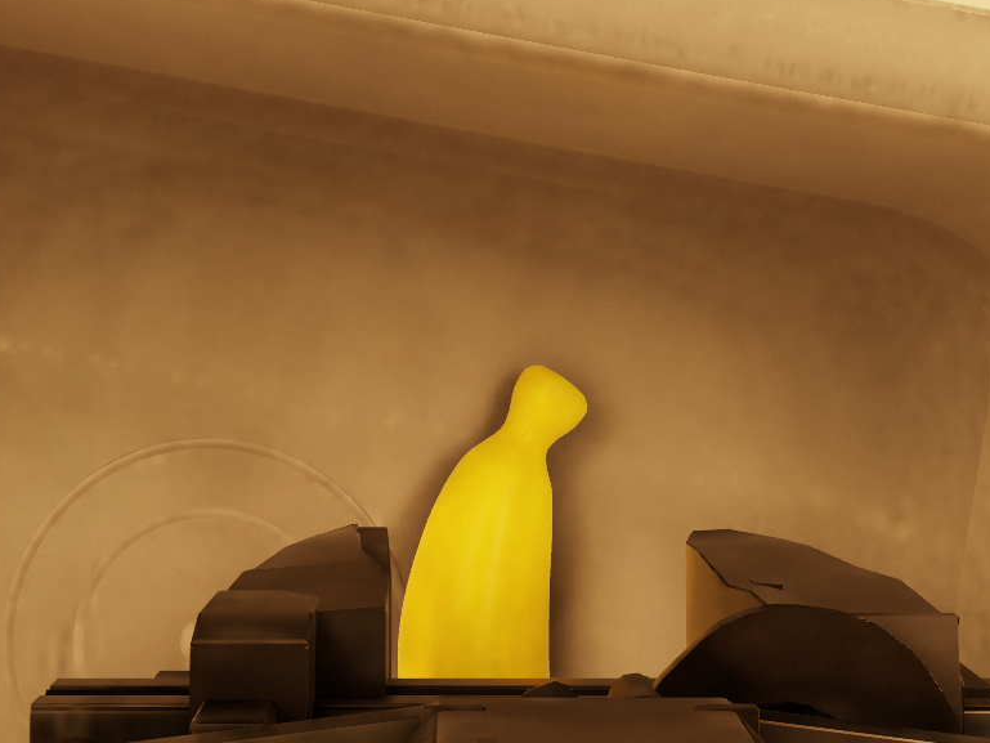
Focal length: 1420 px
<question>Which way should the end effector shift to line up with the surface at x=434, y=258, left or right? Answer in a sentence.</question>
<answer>From the hand's current position, the surface at x=434, y=258 is to the left.</answer>
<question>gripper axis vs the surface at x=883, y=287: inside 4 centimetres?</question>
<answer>No</answer>
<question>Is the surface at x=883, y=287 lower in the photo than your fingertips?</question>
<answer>No.</answer>
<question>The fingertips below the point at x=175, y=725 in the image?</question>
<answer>No.</answer>
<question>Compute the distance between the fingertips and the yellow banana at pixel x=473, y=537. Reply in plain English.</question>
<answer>Straight-line range from the fingertips to the yellow banana at pixel x=473, y=537: 2.0 centimetres.</answer>
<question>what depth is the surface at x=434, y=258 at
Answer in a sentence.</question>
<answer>Relative to the camera, the surface at x=434, y=258 sits at a depth of 21.4 centimetres.</answer>
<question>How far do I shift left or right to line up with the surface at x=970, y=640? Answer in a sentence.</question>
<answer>The off-center distance of the surface at x=970, y=640 from the gripper centerline is 6.4 centimetres to the right.</answer>
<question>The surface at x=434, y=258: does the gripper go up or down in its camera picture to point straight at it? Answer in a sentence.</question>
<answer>As shown by the wrist cam, the gripper reaches the surface at x=434, y=258 in aim by moving up.</answer>
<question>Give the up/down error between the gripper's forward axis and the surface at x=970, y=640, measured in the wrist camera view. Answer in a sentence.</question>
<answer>According to the wrist camera, the surface at x=970, y=640 sits relative to the claw's center line at 0.8 centimetres down.</answer>
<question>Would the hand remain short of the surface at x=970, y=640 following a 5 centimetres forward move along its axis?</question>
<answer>No</answer>
